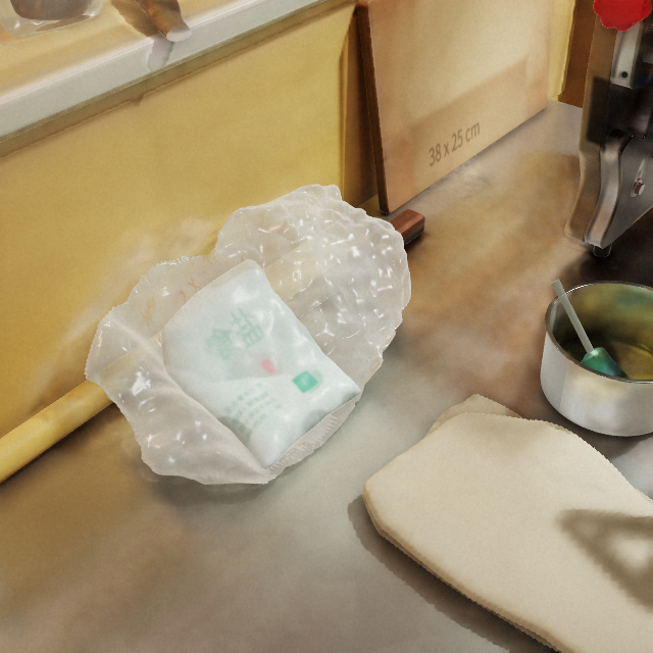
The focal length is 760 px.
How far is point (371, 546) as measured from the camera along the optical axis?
0.592 metres

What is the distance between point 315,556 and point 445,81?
0.609 meters

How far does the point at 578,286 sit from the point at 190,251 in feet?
1.240

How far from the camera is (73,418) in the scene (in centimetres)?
68.3

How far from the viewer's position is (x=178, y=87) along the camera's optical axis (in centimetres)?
67.6

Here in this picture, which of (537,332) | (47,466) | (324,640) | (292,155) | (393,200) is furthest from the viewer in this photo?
(393,200)

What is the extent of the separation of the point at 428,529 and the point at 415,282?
1.094 feet

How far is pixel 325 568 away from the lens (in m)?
0.579

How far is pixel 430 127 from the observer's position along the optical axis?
3.089 feet

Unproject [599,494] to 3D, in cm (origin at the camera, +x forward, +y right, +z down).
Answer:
(58.9, 21.1, 12.9)

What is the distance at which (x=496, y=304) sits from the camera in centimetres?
80.3

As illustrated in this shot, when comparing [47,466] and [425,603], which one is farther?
[47,466]

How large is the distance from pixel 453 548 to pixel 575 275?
15.44 inches

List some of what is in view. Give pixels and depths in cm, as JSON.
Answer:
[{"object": "clear plastic bag", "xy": [361, 265], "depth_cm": 74.9}, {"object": "long wooden rolling pin", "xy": [66, 421], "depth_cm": 67.8}]

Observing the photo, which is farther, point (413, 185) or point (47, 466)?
point (413, 185)

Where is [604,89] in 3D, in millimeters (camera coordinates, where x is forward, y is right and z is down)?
(704, 256, -219)

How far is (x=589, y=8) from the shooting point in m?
1.172

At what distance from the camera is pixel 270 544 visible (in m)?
0.598
